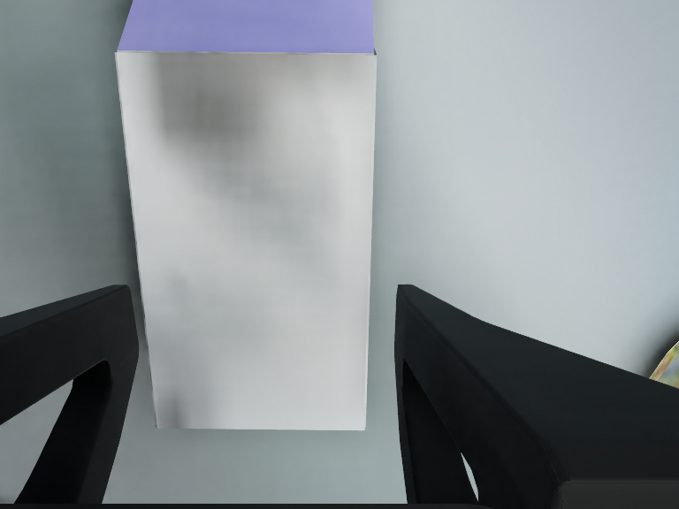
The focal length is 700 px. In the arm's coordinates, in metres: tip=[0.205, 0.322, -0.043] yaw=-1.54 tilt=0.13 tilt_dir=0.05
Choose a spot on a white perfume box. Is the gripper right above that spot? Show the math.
White perfume box: pixel (247, 242)
Going straight down, the gripper lands at: (281, 253)
Error right in the picture: about -0.007 m
Error up in the picture: about 0.002 m
Picture right, in the arm's axes = (cos(yaw), sin(yaw)) = (cos(-1.54), sin(-1.54)) = (0.031, -1.000)
Picture up, in the arm's axes = (-sin(yaw), cos(yaw)) = (1.000, 0.031)
Move = error right * picture right + error up * picture up = -0.007 * (0.031, -1.000) + 0.002 * (1.000, 0.031) = (0.002, 0.007) m
Goal = tip + move = (0.205, 0.322) + (0.002, 0.007) = (0.207, 0.329) m
Length of the move = sqrt(0.002^2 + 0.007^2) = 0.007 m
Lined up (within 0.02 m)? 0.007 < 0.02, so yes
